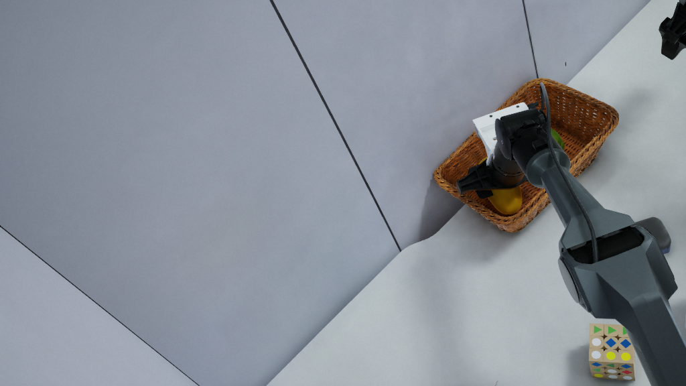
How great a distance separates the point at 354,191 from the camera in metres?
1.046

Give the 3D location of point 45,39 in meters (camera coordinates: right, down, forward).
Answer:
(-0.294, -0.152, 0.659)

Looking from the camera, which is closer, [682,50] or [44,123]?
[44,123]

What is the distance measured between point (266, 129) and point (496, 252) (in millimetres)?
465

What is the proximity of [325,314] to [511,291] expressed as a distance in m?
0.312

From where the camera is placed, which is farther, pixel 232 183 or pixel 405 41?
pixel 405 41

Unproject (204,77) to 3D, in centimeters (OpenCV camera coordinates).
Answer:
(-16.4, -13.7, 79.0)

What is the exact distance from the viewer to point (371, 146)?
1025 millimetres

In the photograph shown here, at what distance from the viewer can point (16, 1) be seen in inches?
24.74

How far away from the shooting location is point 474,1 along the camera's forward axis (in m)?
1.029

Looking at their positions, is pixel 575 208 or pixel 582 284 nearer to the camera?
pixel 582 284

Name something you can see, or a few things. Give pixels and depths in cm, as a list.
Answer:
- wooden puzzle cube (604, 359): 89.2 cm

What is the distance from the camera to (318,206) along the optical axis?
1010 millimetres

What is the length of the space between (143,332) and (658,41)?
1.065 meters

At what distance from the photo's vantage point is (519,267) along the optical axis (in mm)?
1085

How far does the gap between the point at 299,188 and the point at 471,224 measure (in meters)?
0.357

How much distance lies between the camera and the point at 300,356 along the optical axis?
3.695 ft

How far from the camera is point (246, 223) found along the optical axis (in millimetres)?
934
